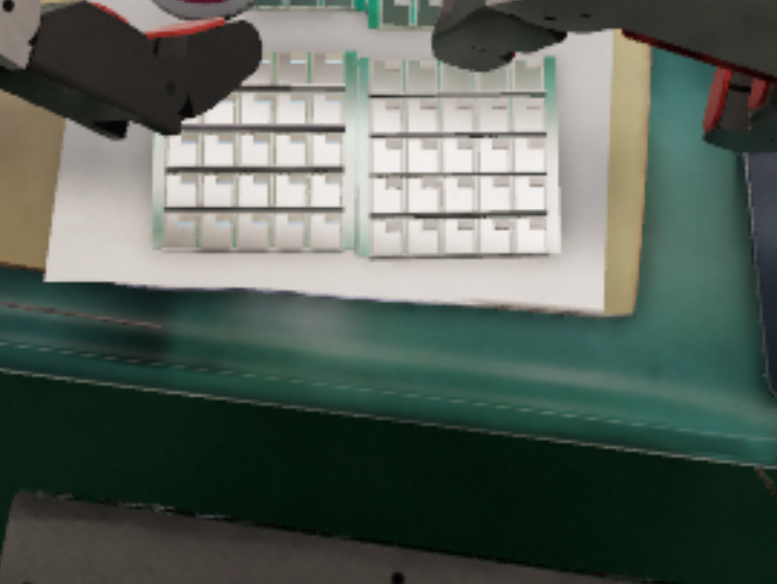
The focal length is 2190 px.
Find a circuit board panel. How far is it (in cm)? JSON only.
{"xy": [323, 211], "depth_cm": 112.1}
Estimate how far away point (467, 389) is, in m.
1.111
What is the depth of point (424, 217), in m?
1.125
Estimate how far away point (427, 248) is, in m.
1.116
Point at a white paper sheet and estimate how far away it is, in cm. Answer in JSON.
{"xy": [116, 243], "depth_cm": 111.2}
